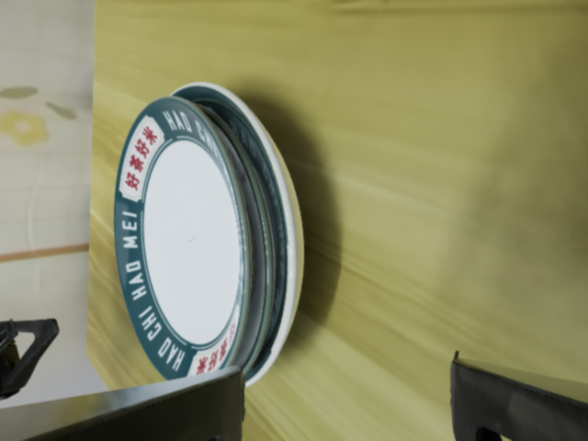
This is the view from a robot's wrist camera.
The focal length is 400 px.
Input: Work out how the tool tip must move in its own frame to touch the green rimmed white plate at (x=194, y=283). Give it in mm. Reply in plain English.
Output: Using the gripper's own axes, the move from the fingertips to the green rimmed white plate at (x=194, y=283) is 106 millimeters left, 23 millimeters down and 176 millimeters forward.
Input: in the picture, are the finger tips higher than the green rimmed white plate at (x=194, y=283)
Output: No.
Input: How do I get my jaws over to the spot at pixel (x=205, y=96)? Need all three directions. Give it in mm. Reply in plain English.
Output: Approximately 92 millimeters left, 102 millimeters up and 173 millimeters forward.
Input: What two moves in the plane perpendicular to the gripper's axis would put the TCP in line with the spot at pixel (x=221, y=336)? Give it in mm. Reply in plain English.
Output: The sideways and vertical offset from the gripper's axis to the spot at pixel (x=221, y=336) is 76 millimeters left and 45 millimeters down.
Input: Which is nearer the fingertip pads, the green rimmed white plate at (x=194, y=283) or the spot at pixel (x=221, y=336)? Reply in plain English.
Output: The spot at pixel (x=221, y=336) sits closer.
